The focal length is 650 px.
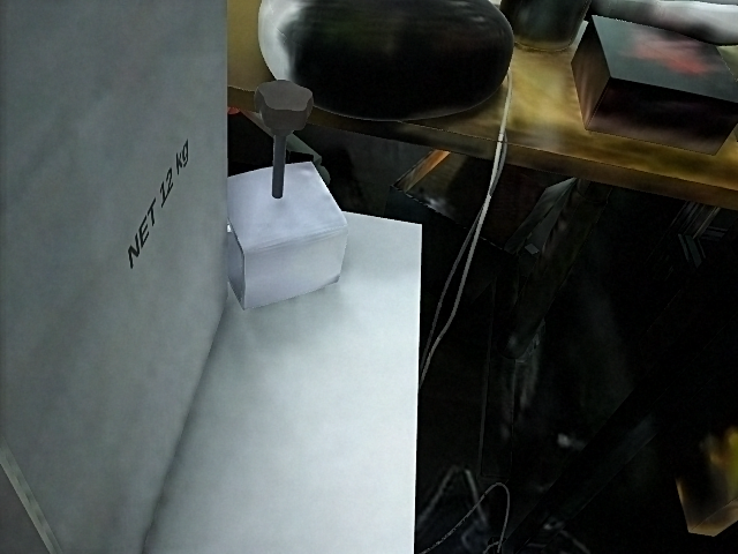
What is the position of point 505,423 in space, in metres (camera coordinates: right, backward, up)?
(0.255, -1.212, -0.273)

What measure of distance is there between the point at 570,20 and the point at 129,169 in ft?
1.67

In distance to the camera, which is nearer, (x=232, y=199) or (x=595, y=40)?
(x=232, y=199)

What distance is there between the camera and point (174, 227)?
29.4 cm

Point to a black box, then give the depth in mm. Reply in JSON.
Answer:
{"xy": [694, 110], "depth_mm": 522}

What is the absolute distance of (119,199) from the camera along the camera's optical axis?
21.8 cm

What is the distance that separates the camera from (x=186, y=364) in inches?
14.67

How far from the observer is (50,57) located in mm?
155

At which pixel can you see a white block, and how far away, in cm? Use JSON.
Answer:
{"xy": [292, 242], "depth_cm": 43.5}

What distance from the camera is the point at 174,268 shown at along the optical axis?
0.31 m

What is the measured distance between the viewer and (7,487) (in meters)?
0.18

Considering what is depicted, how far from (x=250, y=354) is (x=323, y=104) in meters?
0.19

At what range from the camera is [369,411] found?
1.412 feet

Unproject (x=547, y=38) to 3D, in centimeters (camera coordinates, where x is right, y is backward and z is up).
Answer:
(16.9, -61.4, 22.5)

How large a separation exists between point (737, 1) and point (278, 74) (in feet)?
1.33

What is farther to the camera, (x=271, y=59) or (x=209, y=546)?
(x=271, y=59)

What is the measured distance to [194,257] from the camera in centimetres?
34.4

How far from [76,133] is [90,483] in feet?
0.44

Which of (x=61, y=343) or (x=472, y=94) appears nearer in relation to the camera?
(x=61, y=343)
